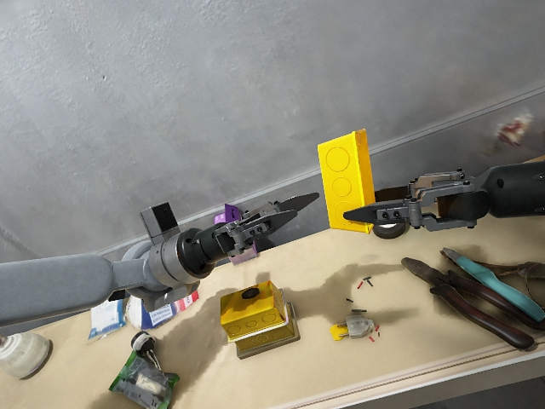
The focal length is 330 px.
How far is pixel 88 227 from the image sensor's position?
719mm

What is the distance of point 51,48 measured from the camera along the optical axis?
0.510 meters

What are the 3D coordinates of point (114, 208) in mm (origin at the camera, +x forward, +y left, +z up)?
(697, 333, -8)

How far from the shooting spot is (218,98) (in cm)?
58.4

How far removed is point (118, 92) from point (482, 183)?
548 millimetres

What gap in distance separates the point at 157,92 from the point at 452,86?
53.6 centimetres

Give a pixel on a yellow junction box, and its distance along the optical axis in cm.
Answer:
(341,179), 33.8 cm

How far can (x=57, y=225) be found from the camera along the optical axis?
2.311ft

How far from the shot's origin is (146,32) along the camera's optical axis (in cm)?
51.3

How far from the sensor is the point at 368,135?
659 mm

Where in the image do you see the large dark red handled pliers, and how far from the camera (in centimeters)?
[426,273], 55.9 centimeters

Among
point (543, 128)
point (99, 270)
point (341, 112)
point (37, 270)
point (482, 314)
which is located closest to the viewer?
point (37, 270)

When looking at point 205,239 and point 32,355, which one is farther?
point 32,355

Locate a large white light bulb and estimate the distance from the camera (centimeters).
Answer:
(18,360), 69.5 centimeters

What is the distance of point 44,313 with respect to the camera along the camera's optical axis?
398mm

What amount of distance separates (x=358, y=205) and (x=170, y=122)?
1.337 ft

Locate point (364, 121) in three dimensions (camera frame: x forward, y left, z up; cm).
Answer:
(63.9, -17.7, 16.1)

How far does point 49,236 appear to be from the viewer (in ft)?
2.361

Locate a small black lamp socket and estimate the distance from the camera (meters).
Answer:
(145, 346), 0.635 meters

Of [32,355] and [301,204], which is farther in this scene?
[32,355]

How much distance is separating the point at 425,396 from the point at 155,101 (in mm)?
638
